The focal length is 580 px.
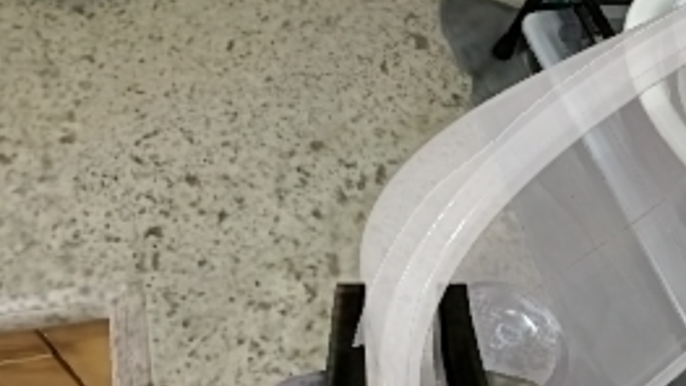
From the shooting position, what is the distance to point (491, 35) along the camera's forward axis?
1.529ft

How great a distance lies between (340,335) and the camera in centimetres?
11.6

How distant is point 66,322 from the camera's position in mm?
305

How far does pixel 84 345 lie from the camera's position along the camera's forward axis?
43.2 cm
